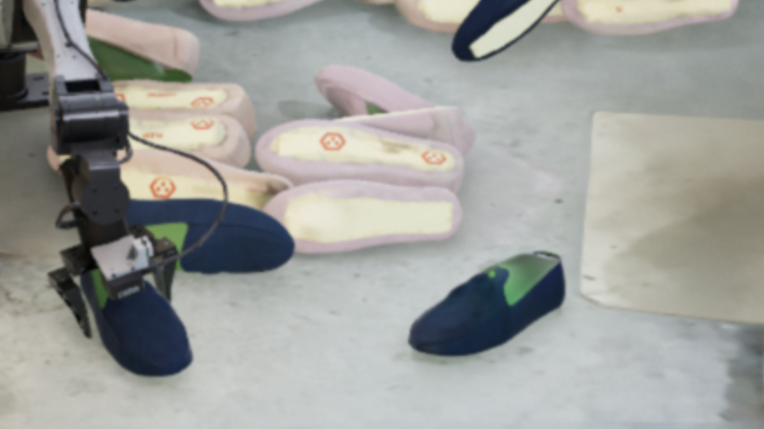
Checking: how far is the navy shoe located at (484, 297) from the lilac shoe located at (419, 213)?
Going straight from the navy shoe located at (484, 297) to the lilac shoe located at (419, 213) covers 0.22m.
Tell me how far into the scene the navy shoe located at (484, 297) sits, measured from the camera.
The picture puts the navy shoe located at (484, 297) at a depth of 4.48m.
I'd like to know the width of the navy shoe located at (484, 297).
From the image, the width of the navy shoe located at (484, 297) is estimated at 0.09m.
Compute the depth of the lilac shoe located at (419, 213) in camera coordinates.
The range from the camera to the lilac shoe located at (419, 213) is 4.68m.
